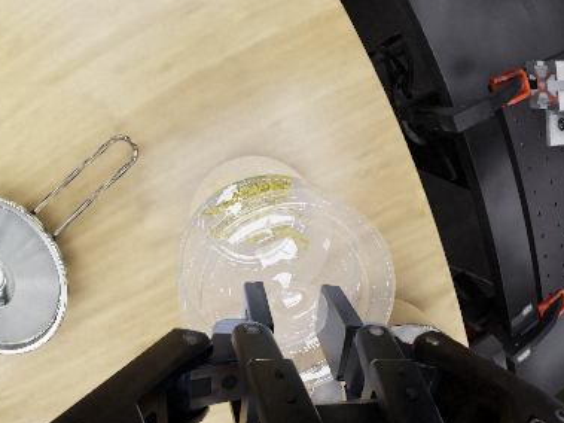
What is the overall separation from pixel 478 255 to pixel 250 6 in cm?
113.3

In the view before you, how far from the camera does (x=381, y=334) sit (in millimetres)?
127

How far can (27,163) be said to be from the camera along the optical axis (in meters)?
0.26

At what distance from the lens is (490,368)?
4.40 inches

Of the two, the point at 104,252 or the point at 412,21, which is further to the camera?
the point at 412,21

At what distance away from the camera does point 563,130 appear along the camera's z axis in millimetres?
371

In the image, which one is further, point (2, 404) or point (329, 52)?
point (2, 404)

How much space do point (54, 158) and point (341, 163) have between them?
19.4 centimetres

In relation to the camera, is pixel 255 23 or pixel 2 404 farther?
pixel 2 404

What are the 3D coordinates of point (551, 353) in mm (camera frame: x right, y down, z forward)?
(357, 169, 473)

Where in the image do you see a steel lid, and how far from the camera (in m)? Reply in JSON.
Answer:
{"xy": [8, 273], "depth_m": 0.250}

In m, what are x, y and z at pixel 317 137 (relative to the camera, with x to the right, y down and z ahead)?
(0.024, -0.049, 0.288)

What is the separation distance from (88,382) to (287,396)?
0.29m

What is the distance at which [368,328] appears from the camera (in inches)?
5.14

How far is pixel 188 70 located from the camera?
0.869 feet

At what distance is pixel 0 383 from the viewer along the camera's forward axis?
0.29m

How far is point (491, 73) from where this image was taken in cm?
36.9

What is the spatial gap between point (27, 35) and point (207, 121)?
13.8cm
